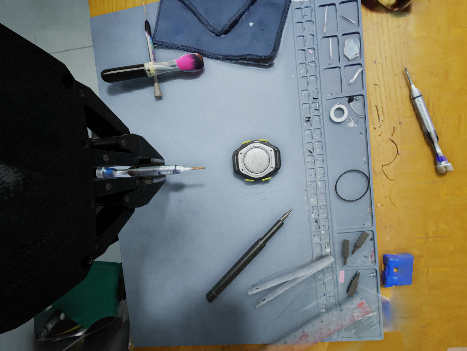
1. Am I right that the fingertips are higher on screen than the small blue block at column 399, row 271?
Yes.
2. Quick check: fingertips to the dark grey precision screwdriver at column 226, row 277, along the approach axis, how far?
0.8 inches.
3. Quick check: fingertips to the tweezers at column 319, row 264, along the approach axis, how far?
0.9 inches.
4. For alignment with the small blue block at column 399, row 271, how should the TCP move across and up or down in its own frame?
9.6 inches right, 3.9 inches down.
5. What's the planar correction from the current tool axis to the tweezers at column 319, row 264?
6.5 inches right, 3.8 inches down.
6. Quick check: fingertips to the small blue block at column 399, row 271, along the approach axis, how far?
1.0 inches.
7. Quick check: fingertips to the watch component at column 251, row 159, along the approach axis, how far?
0.7 inches.
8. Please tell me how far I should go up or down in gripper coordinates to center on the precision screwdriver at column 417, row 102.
2.5 inches up.
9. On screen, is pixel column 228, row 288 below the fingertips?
Yes.
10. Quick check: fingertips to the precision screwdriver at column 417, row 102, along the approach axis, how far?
1.0 inches.
